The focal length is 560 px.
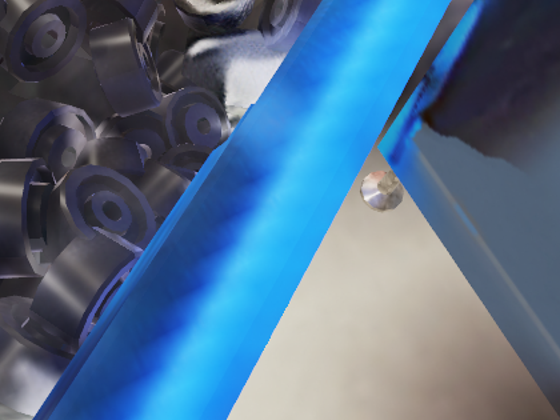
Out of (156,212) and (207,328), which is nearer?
(207,328)

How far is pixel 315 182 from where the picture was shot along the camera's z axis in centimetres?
8.1

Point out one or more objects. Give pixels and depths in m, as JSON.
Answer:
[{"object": "blue parts bin", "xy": [211, 344], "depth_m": 0.072}]

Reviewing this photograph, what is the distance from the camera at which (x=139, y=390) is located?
0.069 metres

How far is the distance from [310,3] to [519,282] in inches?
16.30

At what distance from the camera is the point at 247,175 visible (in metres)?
0.080

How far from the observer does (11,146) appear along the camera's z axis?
14.0cm

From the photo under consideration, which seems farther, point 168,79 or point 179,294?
point 168,79

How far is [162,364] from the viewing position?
0.070m

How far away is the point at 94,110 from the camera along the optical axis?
17.5 cm

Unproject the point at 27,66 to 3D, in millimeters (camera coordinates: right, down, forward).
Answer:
(-70, -40, 148)

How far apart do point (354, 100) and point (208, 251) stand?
0.107 feet

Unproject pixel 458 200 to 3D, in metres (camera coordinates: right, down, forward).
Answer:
(0.166, -0.010, 0.546)

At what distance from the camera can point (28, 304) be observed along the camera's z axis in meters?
0.127

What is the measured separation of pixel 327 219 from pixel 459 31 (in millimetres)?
405

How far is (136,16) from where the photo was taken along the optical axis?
6.37 inches

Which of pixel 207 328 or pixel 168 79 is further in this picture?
pixel 168 79
